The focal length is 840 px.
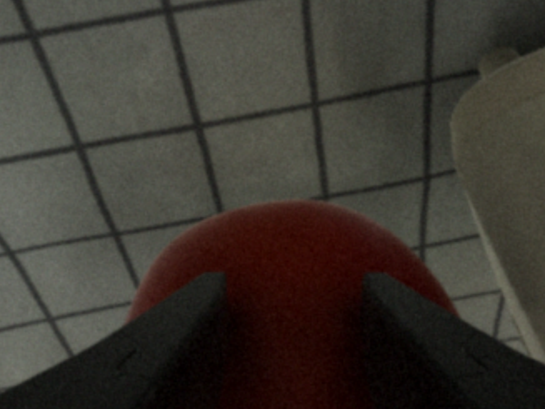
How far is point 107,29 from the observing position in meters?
0.243

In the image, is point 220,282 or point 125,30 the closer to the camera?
point 220,282

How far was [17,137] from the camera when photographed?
270 millimetres

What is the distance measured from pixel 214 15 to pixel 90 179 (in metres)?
0.078

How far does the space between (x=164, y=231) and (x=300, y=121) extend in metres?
0.071

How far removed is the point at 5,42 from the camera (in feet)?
0.790

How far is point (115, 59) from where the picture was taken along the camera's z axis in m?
0.252

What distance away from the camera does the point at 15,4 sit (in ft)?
0.758

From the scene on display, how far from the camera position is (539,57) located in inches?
9.58

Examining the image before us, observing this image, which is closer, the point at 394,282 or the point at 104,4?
the point at 394,282

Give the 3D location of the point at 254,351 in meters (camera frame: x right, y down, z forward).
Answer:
(-0.003, 0.026, 0.151)

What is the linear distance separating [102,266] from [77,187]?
0.160 ft

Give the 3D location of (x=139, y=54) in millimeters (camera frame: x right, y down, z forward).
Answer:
(-40, -45, 252)

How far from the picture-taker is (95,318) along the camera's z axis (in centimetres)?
35.4

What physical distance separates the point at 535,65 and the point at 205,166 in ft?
0.374

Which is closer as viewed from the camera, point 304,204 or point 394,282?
point 394,282

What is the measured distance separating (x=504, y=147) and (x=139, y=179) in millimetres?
126

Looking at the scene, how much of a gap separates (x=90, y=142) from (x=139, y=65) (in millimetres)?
36

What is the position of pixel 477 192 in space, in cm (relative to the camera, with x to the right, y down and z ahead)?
(5.8, -0.3, 23.5)

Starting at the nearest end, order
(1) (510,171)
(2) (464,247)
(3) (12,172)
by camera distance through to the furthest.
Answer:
1. (1) (510,171)
2. (3) (12,172)
3. (2) (464,247)

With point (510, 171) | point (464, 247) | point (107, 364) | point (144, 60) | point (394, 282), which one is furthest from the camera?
point (464, 247)

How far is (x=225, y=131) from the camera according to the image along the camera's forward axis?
28.0 centimetres

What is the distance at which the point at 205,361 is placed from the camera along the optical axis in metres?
0.127
